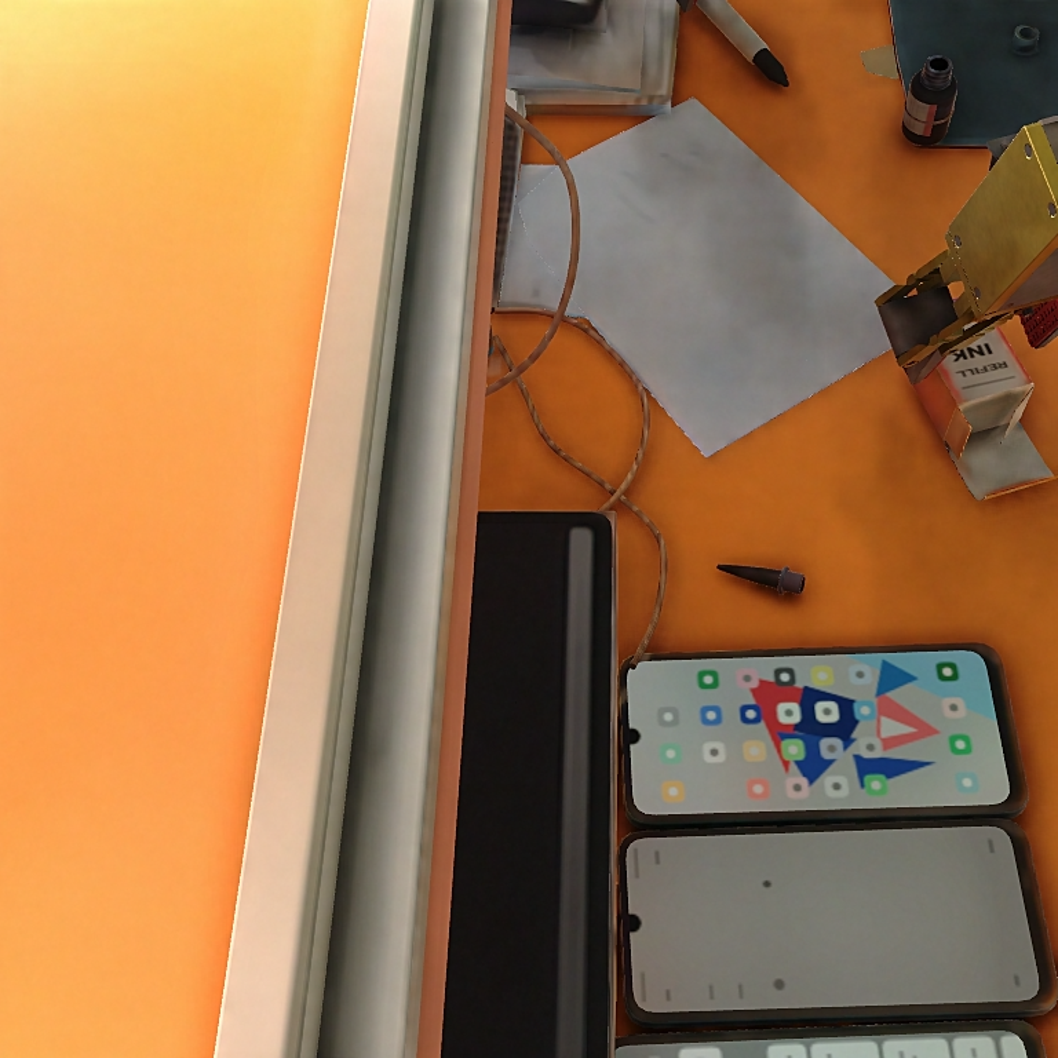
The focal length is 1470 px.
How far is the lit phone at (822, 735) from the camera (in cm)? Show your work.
True size ≈ 17.3 cm
Edges: (620, 742), (1016, 729)
Apparent size = sqrt((1016 - 620)^2 + (742 - 729)^2) = 396 px
Distance = focal length * true size / apparent size = 1470 * 17.3 / 396 = 64.2 cm
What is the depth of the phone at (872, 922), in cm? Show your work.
True size ≈ 17.2 cm
Edges: (620, 931), (1044, 916)
Apparent size = sqrt((1044 - 620)^2 + (931 - 916)^2) = 424 px
Distance = focal length * true size / apparent size = 1470 * 17.2 / 424 = 59.6 cm
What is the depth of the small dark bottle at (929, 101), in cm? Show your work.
True size ≈ 5.1 cm
Edges: (918, 145), (942, 56)
Apparent size = sqrt((942 - 918)^2 + (145 - 56)^2) = 92 px
Distance = focal length * true size / apparent size = 1470 * 5.1 / 92 = 81.5 cm
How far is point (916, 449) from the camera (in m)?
0.73
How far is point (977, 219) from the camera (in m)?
0.57
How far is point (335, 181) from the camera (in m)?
0.42
